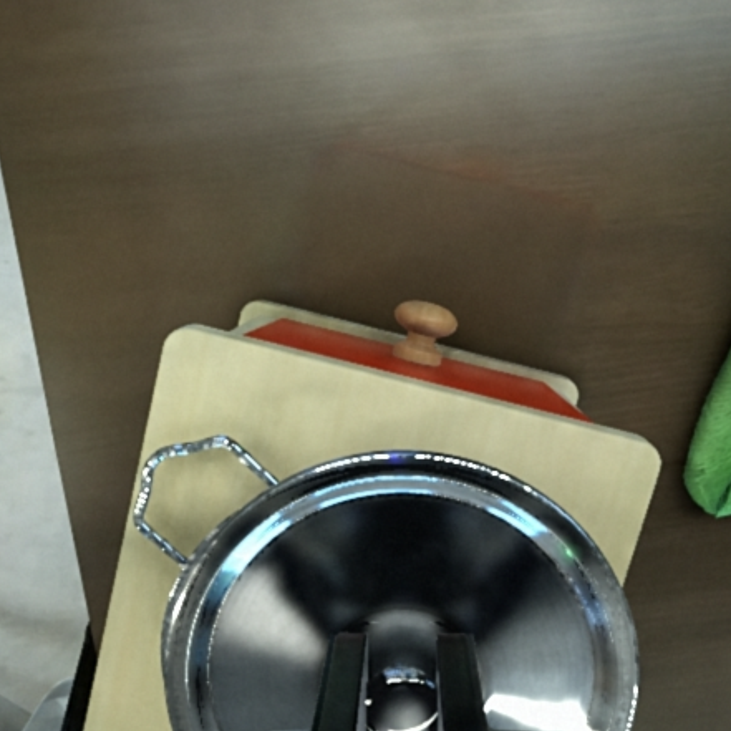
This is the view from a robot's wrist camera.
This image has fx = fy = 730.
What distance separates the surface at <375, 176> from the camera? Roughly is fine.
30 centimeters
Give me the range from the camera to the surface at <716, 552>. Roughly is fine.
33 centimeters
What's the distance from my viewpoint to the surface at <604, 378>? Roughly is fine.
31 centimeters
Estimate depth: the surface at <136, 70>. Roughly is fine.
30 centimeters
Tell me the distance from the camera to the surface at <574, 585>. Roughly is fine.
15 centimeters
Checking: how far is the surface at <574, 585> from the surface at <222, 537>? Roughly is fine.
7 centimeters
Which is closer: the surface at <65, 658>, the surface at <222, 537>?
the surface at <222, 537>
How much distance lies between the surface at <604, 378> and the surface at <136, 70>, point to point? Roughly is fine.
24 centimeters
